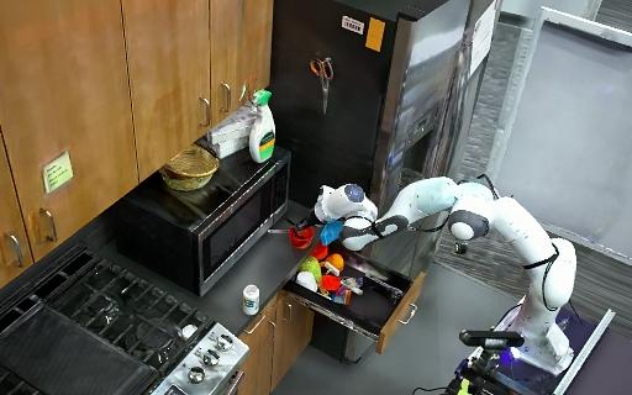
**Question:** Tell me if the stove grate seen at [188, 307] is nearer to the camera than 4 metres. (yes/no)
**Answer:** Yes

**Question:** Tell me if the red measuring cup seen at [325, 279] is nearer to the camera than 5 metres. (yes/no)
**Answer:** Yes

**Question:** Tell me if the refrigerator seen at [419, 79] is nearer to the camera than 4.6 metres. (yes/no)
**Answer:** Yes

